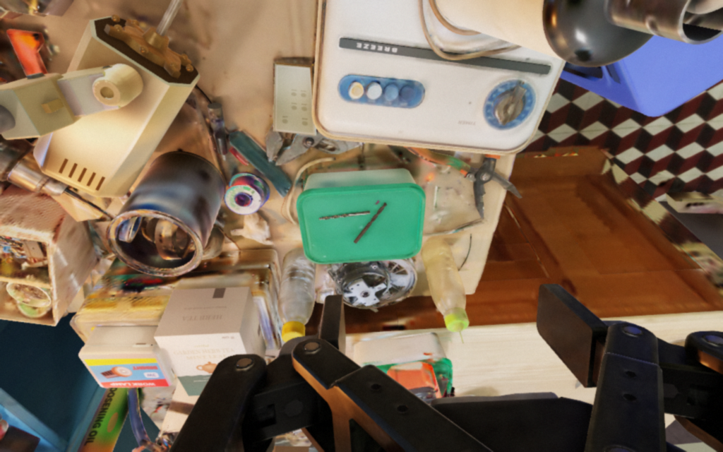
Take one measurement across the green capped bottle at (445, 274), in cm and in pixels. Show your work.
True size ≈ 4.7 cm
Opposite edges: (428, 279), (458, 272)
Apparent size = √((458 − 428)² + (279 − 272)²) = 31 px
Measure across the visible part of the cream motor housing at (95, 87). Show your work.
True size ≈ 17.5 cm
Opposite edges: (43, 172), (138, 21)
Apparent size = √((138 − 43)² + (172 − 21)²) = 178 px
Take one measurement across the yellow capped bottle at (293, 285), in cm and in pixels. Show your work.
True size ≈ 5.1 cm
Opposite edges: (280, 285), (314, 286)
Apparent size = √((314 − 280)² + (286 − 285)²) = 34 px
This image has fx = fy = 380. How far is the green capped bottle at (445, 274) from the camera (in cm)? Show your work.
Distance = focal length × true size / apparent size = 380 × 4.7 / 31 = 57.6 cm
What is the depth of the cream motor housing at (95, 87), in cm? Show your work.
Distance = focal length × true size / apparent size = 380 × 17.5 / 178 = 37.4 cm
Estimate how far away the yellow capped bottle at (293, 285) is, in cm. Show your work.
Distance = focal length × true size / apparent size = 380 × 5.1 / 34 = 57.0 cm
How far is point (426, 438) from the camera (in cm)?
7.0
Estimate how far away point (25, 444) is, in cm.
56.7
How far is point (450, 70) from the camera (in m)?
0.413
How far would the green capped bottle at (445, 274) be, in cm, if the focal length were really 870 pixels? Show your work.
Distance = focal length × true size / apparent size = 870 × 4.7 / 31 = 131.9 cm
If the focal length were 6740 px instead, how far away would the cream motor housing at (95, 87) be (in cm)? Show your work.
Distance = focal length × true size / apparent size = 6740 × 17.5 / 178 = 662.6 cm
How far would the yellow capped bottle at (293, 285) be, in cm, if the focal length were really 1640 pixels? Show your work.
Distance = focal length × true size / apparent size = 1640 × 5.1 / 34 = 246.0 cm
